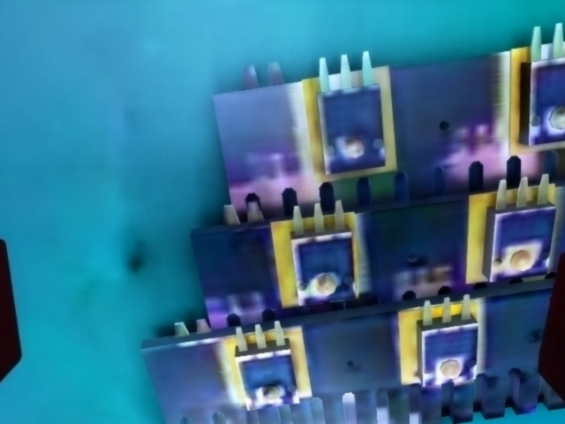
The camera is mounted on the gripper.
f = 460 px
How far does point (261, 293) lie from the point of view of this shot? Use a full sentence. Point (261, 293) appears at a camera distance of 13.2 cm.
Give me the range from the camera to point (466, 230). Use a full sentence. Point (466, 230) appears at a camera distance of 12.8 cm.
Is point (290, 288) less than 30 cm out from the lens? (Y/N) Y
